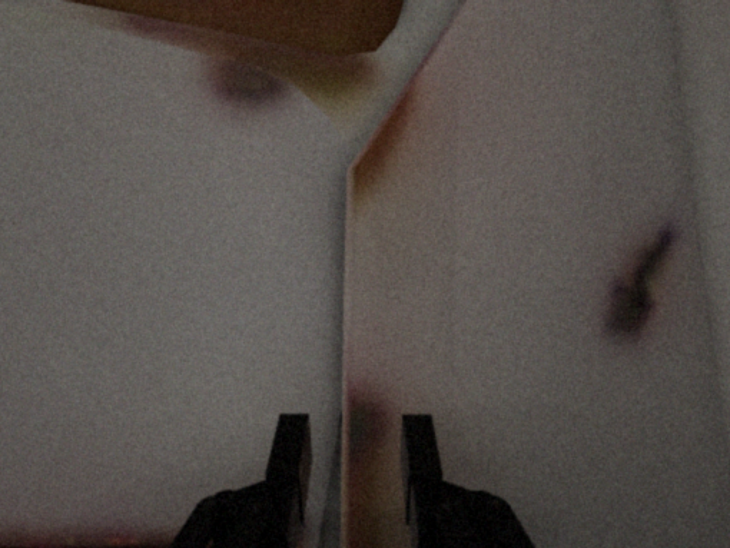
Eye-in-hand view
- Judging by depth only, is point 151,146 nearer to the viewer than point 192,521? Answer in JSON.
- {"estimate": false}
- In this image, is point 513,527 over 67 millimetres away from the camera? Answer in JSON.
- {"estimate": true}
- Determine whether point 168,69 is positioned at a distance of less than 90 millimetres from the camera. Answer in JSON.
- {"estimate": false}
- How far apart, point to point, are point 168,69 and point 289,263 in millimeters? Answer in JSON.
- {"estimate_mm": 84}
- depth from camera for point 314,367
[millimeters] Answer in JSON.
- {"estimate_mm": 178}
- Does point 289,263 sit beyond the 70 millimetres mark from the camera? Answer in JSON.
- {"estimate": true}
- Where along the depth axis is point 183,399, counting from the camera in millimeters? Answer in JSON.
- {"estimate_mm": 173}
